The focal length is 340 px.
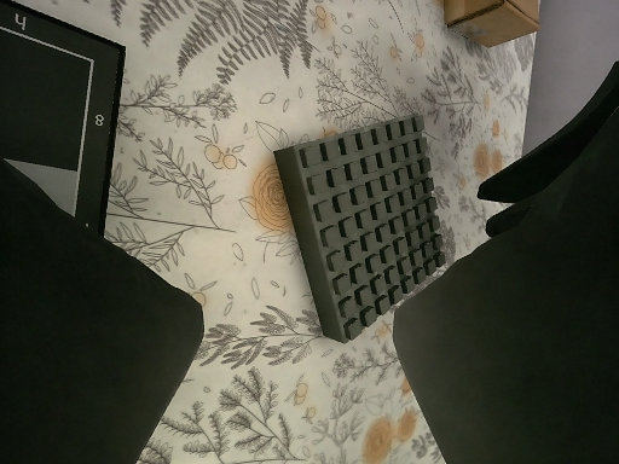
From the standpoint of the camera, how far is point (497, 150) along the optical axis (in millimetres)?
413

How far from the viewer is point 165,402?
7.7 centimetres

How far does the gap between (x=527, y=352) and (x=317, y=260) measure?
0.557 feet

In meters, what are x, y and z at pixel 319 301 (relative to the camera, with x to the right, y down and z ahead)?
(0.007, 0.046, 0.226)

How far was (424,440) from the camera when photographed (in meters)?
0.33

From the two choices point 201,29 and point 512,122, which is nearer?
point 201,29

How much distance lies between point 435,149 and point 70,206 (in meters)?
0.30

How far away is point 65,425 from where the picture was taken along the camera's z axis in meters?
0.05

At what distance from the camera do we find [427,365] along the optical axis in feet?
0.25

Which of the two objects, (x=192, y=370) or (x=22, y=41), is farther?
(x=192, y=370)

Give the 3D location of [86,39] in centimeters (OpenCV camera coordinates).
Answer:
(-7.1, -6.2, 11.0)

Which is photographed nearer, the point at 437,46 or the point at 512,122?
the point at 437,46

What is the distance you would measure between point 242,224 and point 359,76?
0.14m

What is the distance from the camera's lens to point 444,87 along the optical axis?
12.94 inches

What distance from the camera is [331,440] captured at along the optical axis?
0.25m

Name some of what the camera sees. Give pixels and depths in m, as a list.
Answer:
- dark grey studded block (366, 221): 0.224 m

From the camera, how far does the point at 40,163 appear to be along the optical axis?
10.3 centimetres

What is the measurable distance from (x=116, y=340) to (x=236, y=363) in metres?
0.15
